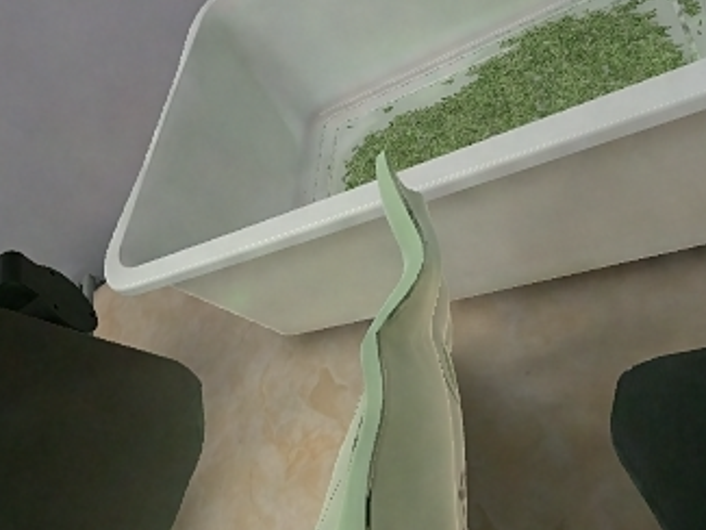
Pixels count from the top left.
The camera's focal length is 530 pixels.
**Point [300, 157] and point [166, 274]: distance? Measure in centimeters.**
27.1 centimeters

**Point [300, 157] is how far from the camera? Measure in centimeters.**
53.7 centimeters

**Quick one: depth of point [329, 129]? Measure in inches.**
21.6 inches

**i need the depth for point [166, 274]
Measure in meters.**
0.296 meters

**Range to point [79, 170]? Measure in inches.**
24.0 inches

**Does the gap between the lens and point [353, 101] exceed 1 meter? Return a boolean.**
false

